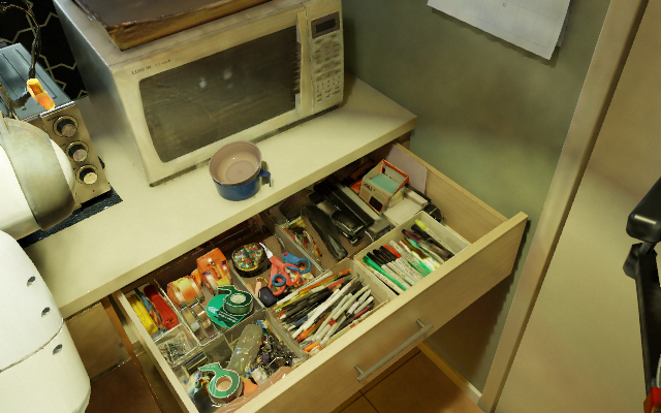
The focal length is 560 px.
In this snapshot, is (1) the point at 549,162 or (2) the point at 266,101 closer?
(1) the point at 549,162

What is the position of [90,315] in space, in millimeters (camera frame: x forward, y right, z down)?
(1094, -466, 211)

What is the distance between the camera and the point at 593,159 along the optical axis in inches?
41.94

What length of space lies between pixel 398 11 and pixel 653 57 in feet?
1.894

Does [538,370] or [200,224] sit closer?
[200,224]

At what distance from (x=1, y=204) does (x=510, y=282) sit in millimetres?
1194

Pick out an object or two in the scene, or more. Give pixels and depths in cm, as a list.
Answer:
- small open box (381,191): 140.3 cm
- open drawer (379,329): 106.0 cm

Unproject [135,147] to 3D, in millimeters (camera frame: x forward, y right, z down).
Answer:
(1158, -399, -122)

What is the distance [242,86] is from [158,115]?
0.624 ft

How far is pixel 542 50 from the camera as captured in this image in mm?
992

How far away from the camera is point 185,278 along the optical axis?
4.095ft

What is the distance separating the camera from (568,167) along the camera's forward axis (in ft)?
3.570

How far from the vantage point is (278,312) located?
1.201 meters

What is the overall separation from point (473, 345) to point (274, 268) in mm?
744

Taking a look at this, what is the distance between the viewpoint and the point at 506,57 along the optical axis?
1100 millimetres

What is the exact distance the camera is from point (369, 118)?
141.4 centimetres

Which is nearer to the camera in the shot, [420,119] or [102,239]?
[102,239]

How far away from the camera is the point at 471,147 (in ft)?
4.275
